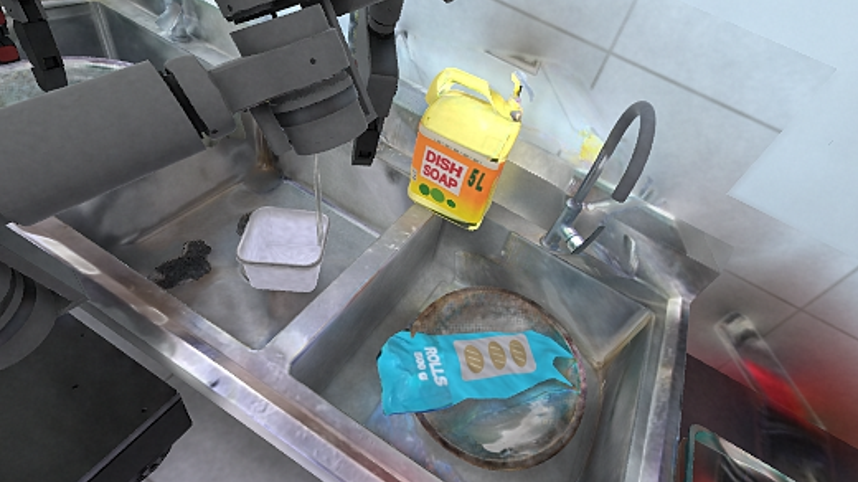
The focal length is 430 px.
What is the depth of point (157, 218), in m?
1.00
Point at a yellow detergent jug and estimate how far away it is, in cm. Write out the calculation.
Pixel: (443, 155)
Endpoints: (444, 217), (482, 79)
Size in the image = √((482 - 444)² + (217 - 79)²) = 143 px
Real size ≈ 30.2 cm
Distance from the camera = focal length × real size / size in the image = 430 × 30.2 / 143 = 90.8 cm
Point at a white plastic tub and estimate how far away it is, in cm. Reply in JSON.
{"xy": [273, 250], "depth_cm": 106.8}
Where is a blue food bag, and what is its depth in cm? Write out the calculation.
Pixel: (428, 357)
Endpoints: (379, 373), (574, 357)
Size in the image = √((574 - 379)² + (373 - 357)²) = 196 px
Real size ≈ 41.7 cm
Distance from the camera = focal length × real size / size in the image = 430 × 41.7 / 196 = 91.5 cm
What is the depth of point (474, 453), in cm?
79.3
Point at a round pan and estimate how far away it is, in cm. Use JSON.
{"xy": [509, 446], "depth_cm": 81.9}
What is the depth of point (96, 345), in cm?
94.2
